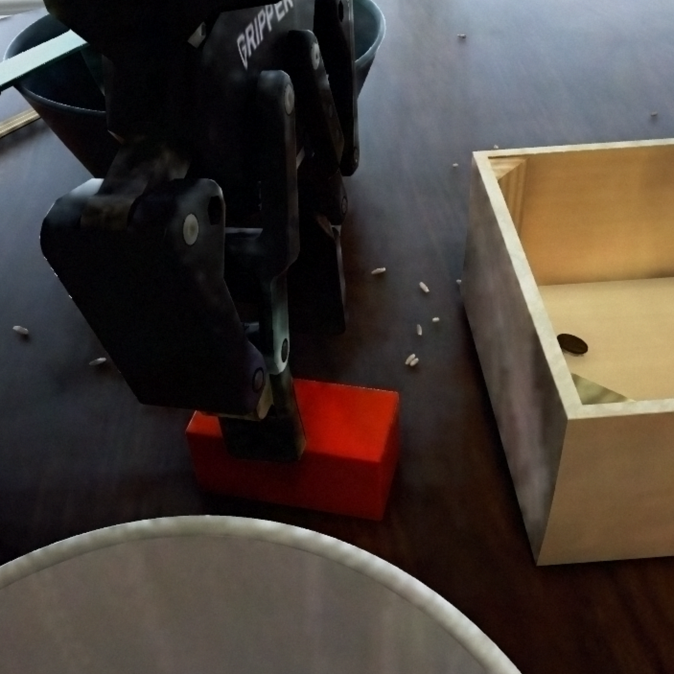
### Verify: the spot at pixel <11, 453> has smaller depth from the camera than the spot at pixel <151, 201>.
no

### the depth at the spot at pixel <498, 52>?
roughly 0.527 metres

### Determine whether the spot at pixel <483, 0> is positioned farther from the camera than the spot at pixel <220, 475>.
yes

